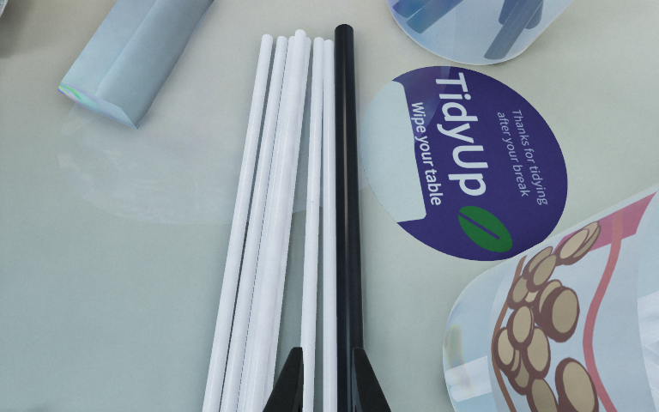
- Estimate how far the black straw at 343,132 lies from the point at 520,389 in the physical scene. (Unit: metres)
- Somewhere around 0.127 metres.
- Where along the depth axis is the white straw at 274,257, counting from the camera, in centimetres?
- It's roughly 15.5 centimetres from the lens.
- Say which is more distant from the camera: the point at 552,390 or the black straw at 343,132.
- The black straw at 343,132 is further.
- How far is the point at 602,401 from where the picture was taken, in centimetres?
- Maybe 7.3 centimetres.
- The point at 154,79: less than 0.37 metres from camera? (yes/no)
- Yes.
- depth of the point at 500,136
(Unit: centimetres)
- The camera is 20.8 centimetres from the point at 500,136.
